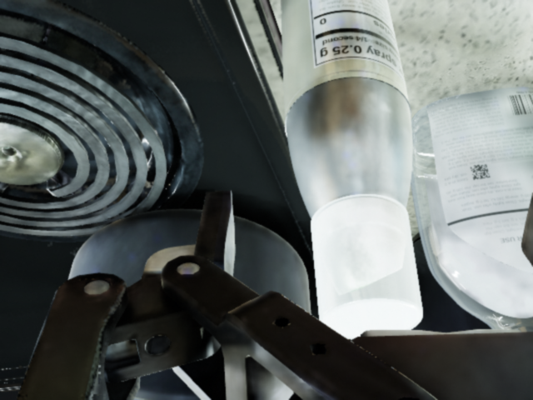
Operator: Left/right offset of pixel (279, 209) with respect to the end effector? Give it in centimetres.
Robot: left: 2.3
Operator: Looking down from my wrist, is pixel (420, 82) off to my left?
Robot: No.
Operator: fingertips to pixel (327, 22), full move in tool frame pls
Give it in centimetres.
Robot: left: 0.7, up: 3.9, forward: 8.6
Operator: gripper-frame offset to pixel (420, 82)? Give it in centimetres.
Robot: right: 7.2, down: 2.2, forward: 21.6
